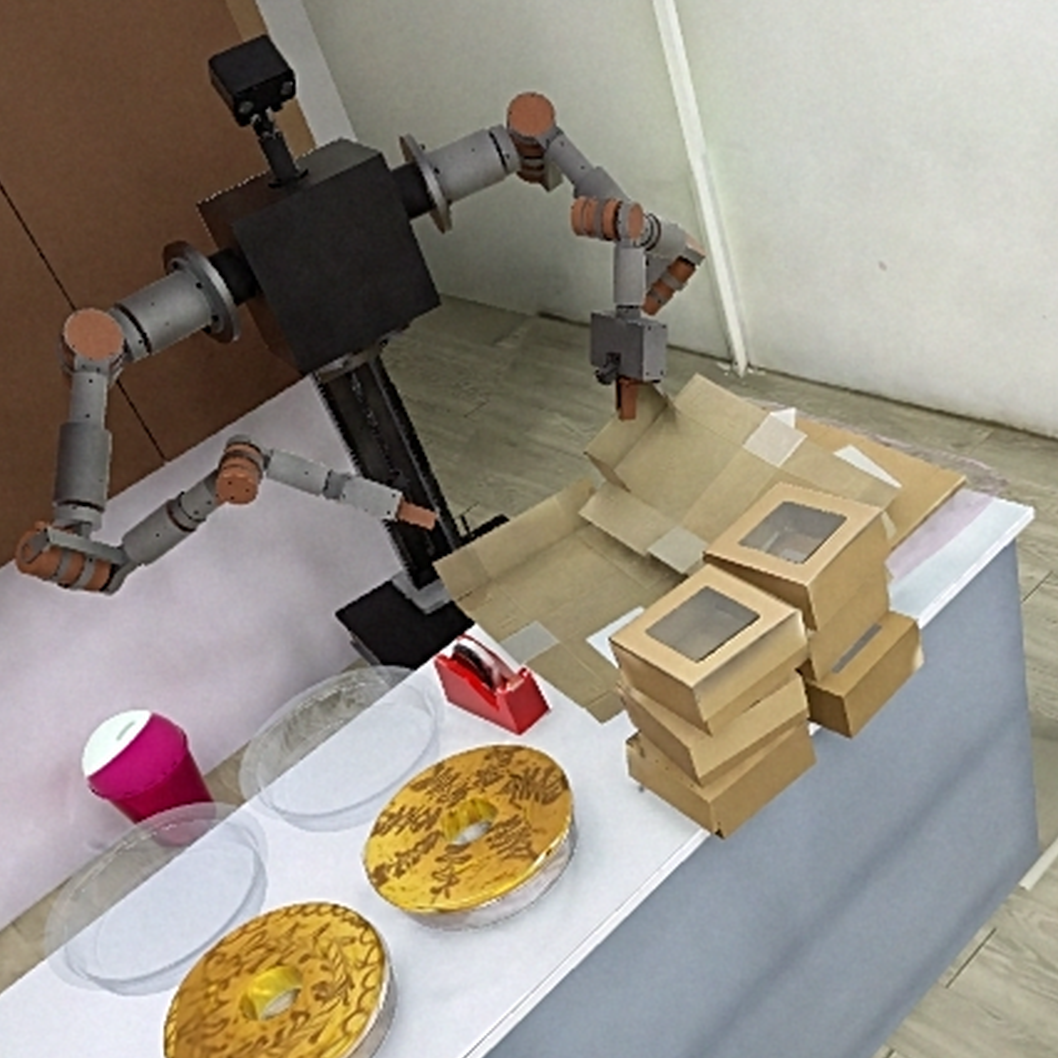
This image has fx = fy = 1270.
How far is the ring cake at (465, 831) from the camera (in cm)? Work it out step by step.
Actual size ≈ 27.2 cm
Opposite edges: (370, 879), (568, 780)
Apparent size = √((568 - 370)² + (879 - 780)²) = 221 px
Distance = focal length × actual size / apparent size = 1270 × 27.2 / 221 = 156.3 cm
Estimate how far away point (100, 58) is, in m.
2.24
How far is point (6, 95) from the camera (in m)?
2.16
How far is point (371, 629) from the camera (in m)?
2.84
